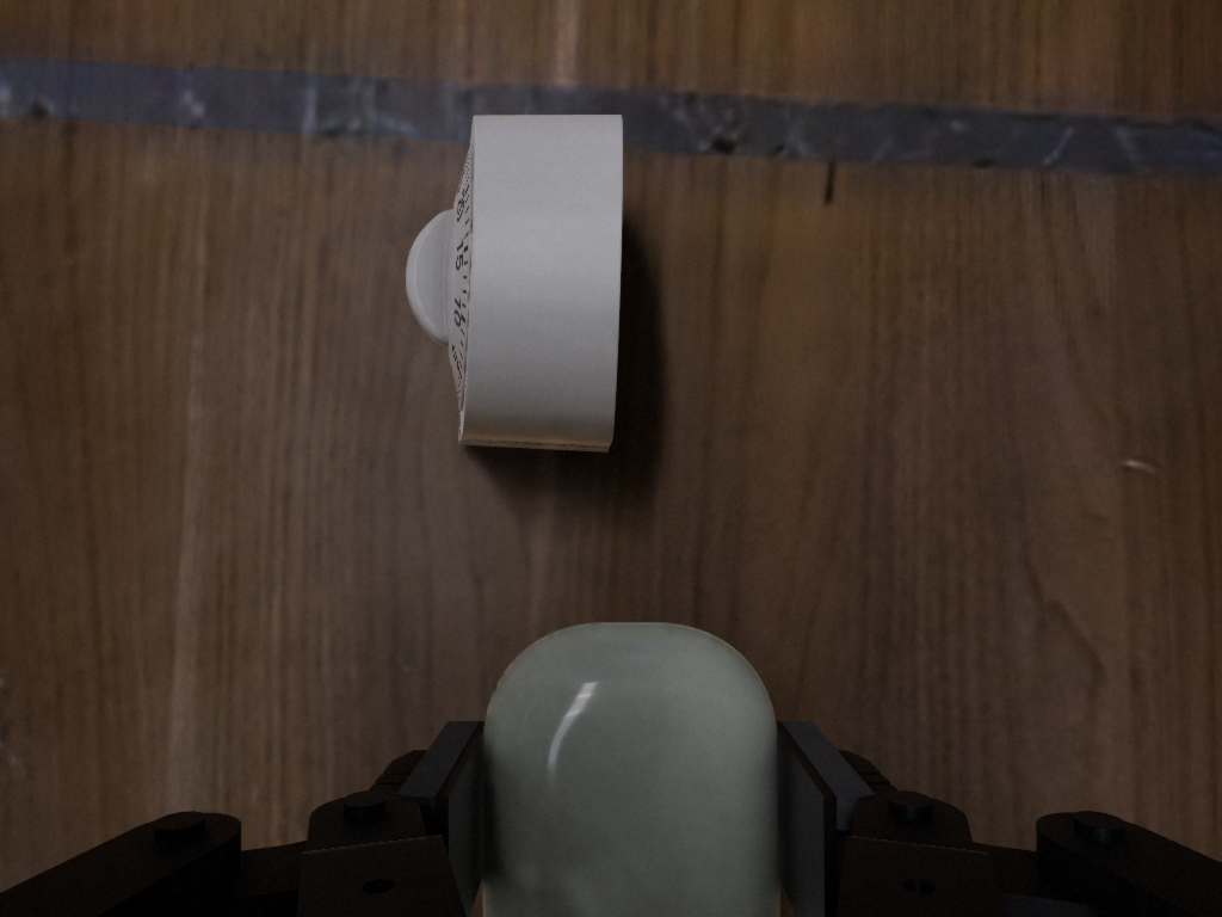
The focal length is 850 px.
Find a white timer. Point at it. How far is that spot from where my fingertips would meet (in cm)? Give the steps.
Where the fingertips would meet: at (629, 792), depth ≈ 13.6 cm
White timer: at (549, 380), depth ≈ 18.6 cm
Ahead = object depth − fingertip depth = 18.6 − 13.6 = 5.0 cm
Right of the fingertips ≈ -1.6 cm
Down from the fingertips ≈ -7.0 cm
Distance = √(ahead² + right² + down²) = √(5.0² + (-1.6)² + (-7.0)²) = 8.7 cm
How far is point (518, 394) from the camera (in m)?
0.189
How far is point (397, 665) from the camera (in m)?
0.257
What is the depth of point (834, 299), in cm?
26.4
